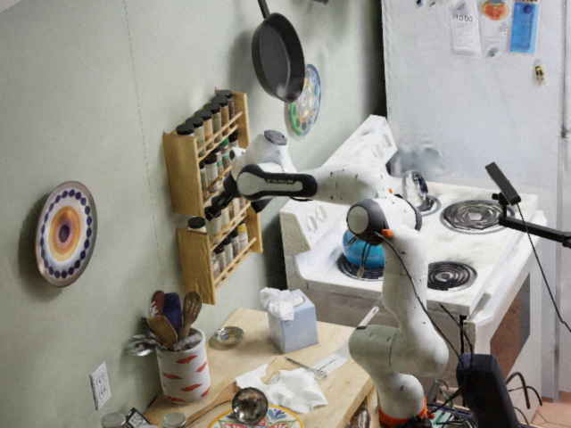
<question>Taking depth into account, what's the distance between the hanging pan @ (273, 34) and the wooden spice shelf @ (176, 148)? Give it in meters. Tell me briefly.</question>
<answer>~0.60m</answer>
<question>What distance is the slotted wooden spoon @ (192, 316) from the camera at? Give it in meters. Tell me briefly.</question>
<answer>Roughly 3.66m from the viewpoint.</answer>
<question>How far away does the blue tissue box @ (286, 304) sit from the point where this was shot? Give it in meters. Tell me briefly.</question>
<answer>Roughly 3.81m.</answer>
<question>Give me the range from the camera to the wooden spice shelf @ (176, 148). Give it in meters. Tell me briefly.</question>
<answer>Its depth is about 3.53m.</answer>
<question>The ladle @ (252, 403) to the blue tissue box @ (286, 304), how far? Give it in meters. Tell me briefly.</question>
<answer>Looks like 0.36m.</answer>
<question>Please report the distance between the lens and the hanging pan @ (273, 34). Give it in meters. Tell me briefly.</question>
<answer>The depth is 3.93m.</answer>
